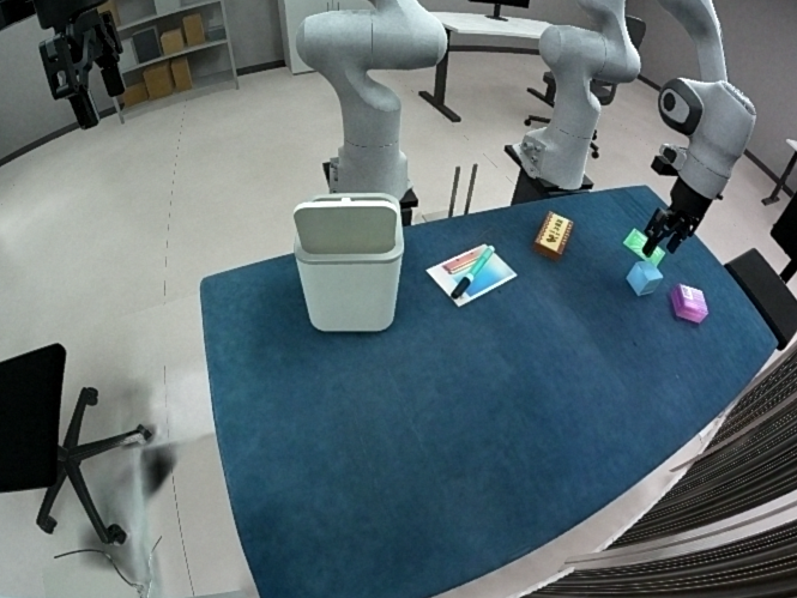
The vector from the light blue cube located at (639,275) to the postcard located at (490,271) has a length of 32 centimetres.
The real-world width of the white bin is close to 13 centimetres.
Between the postcard and the white bin, the object deeper in the scene is the postcard.
In the real world, the longest dimension of the white bin is about 20 centimetres.
